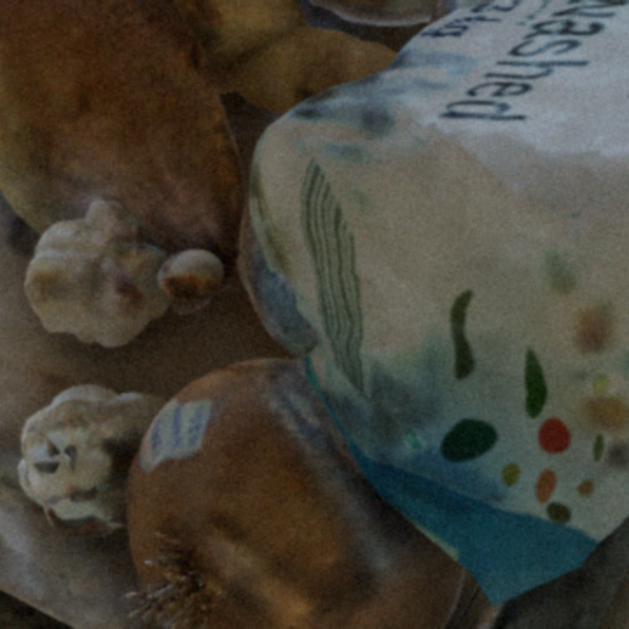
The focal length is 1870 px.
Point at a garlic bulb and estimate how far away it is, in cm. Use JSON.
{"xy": [133, 283], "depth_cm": 50.4}
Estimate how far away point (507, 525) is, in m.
0.427
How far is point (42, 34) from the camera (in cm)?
52.0
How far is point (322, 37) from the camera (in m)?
0.535
